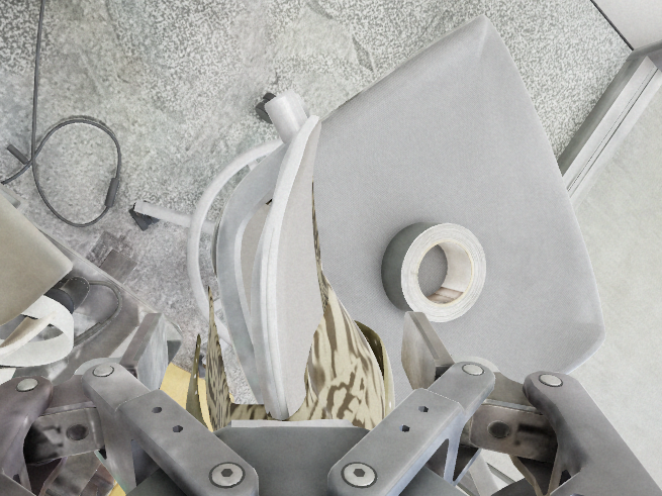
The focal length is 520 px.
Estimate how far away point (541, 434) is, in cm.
13.4
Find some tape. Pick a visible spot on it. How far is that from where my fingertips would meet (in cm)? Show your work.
Where the fingertips would meet: at (284, 321), depth ≈ 19.8 cm
Tape: at (404, 262), depth ≈ 61.0 cm
Ahead = object depth - fingertip depth = 61.0 - 19.8 = 41.2 cm
Right of the fingertips ≈ 15.1 cm
Down from the fingertips ≈ -4.6 cm
Distance = √(ahead² + right² + down²) = √(41.2² + 15.1² + (-4.6)²) = 44.1 cm
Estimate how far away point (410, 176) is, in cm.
64.8
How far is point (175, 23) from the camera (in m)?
1.270
